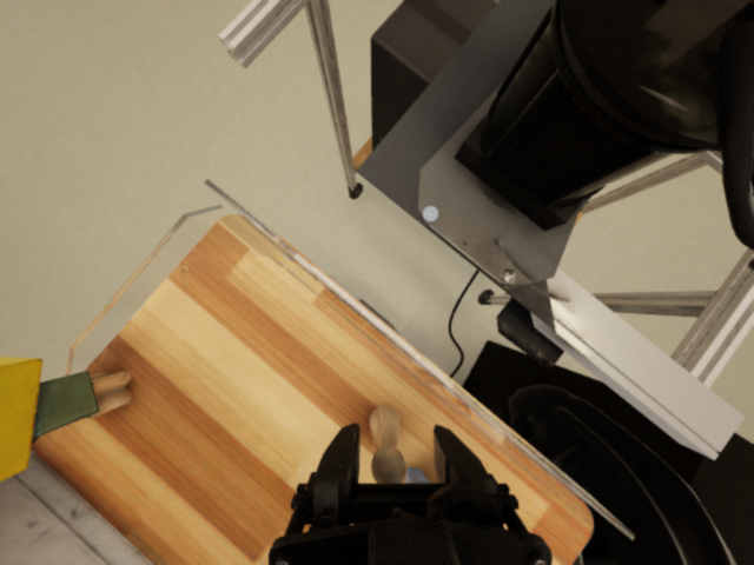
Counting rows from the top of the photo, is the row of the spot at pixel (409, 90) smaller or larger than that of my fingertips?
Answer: smaller
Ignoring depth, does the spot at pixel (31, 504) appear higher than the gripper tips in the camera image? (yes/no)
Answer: no
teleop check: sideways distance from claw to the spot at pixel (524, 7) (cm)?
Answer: right: 10.4 cm
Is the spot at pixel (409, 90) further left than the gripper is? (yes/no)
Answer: no
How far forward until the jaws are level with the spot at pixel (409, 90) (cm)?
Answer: 13.8 cm
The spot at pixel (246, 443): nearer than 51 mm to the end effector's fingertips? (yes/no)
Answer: no
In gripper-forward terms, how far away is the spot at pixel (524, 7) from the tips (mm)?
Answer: 18 mm
